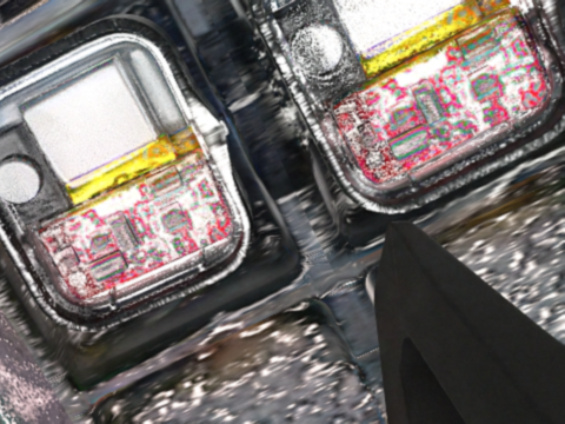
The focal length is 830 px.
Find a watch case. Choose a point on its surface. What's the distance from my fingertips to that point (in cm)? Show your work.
Where the fingertips would meet: pixel (164, 256), depth ~ 11.0 cm
Watch case: pixel (93, 198), depth ~ 13.3 cm
Ahead = object depth - fingertip depth = 13.3 - 11.0 = 2.3 cm
Right of the fingertips ~ -1.2 cm
Down from the fingertips ~ -0.8 cm
Total distance = sqrt(ahead**2 + right**2 + down**2) = sqrt(2.3**2 + (-1.2)**2 + (-0.8)**2) = 2.7 cm
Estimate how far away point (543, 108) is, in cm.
12.3
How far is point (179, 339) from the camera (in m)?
0.13
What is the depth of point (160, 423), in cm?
14.4
